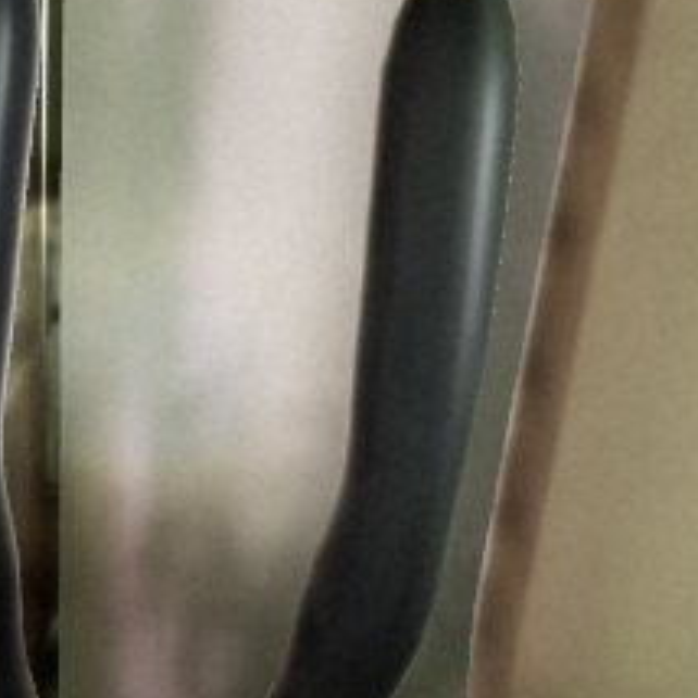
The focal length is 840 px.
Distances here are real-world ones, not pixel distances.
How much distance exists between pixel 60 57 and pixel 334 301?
4.9 cm

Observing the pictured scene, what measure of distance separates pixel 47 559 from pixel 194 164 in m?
0.070

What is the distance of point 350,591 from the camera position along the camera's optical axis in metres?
0.094

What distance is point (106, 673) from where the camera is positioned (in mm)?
141

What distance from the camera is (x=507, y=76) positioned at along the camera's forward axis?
0.248 feet

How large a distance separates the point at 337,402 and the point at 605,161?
0.051m

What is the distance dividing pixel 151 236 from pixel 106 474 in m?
0.039

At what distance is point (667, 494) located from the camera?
0.283ft

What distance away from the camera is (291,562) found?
4.96 inches

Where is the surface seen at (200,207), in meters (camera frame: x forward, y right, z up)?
(0.109, -0.020, 0.019)

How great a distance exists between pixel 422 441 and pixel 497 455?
0.029m

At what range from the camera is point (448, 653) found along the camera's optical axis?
12.6 cm

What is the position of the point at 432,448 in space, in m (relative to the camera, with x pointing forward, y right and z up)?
(0.088, 0.008, -0.009)

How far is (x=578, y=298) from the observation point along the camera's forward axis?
82 mm

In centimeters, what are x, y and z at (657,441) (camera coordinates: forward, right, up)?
(8.5, 2.7, -0.8)

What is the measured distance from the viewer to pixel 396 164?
7.8 centimetres

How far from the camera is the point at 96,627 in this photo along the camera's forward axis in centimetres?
13.8
